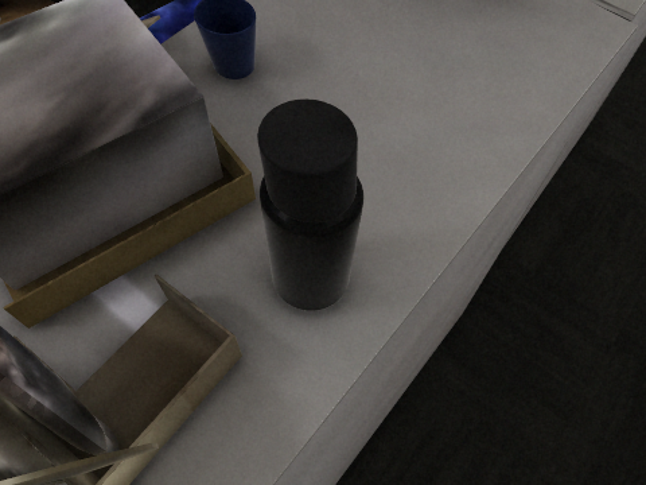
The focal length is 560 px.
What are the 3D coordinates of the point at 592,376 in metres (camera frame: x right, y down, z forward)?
(0.784, 0.389, 1.580)

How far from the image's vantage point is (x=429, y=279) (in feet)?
1.840

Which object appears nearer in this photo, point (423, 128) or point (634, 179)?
point (423, 128)

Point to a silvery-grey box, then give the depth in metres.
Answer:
(90,92), 0.506 metres

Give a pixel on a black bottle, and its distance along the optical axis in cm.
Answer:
(302, 138), 36.4 cm

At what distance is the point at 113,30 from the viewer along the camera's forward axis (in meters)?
0.545

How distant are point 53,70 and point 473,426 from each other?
4.468ft

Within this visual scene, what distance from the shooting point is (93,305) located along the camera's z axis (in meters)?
0.544

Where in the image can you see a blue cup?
[224,46]

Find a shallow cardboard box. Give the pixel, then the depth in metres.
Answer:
(218, 196), 0.558 metres

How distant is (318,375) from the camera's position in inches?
20.17

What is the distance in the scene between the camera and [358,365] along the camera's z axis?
20.34 inches

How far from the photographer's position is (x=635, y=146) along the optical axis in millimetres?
1999

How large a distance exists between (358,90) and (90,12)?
30.3 centimetres

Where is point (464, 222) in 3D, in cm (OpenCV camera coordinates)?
(15.4, -2.1, 59.4)

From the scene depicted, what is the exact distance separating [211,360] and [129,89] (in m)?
0.253

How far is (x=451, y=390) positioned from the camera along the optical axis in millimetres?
1558

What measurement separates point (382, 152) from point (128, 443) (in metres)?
0.394

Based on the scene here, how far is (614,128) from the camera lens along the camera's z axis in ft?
6.687

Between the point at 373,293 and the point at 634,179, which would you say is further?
the point at 634,179
